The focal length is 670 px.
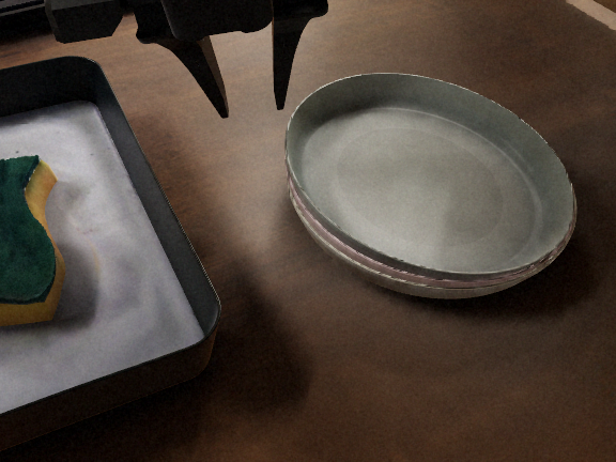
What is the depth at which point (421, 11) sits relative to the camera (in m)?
0.636

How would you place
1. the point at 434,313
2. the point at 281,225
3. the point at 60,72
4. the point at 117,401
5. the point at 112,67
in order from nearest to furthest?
the point at 117,401, the point at 434,313, the point at 281,225, the point at 60,72, the point at 112,67

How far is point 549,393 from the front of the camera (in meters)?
0.363

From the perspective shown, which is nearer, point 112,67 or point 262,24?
point 262,24

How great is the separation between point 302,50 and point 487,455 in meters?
0.370

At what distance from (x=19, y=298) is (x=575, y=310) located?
1.022ft

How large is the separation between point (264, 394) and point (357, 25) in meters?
0.383

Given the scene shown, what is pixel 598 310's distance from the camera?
404mm

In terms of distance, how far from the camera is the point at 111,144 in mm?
458

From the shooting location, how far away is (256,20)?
0.298 m

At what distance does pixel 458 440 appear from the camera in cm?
34.0

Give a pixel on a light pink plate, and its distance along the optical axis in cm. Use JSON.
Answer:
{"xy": [335, 241], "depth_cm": 38.2}

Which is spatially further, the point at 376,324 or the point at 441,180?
the point at 441,180

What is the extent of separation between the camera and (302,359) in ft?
1.197

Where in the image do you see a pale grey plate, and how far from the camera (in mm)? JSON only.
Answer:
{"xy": [405, 141], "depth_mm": 469}

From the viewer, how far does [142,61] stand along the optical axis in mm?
550

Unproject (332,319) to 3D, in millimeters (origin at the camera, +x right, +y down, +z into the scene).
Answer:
(14, 50, 385)

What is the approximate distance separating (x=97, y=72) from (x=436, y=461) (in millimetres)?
337

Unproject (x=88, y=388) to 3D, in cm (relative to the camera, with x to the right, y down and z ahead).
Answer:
(-9.9, 7.1, 29.9)
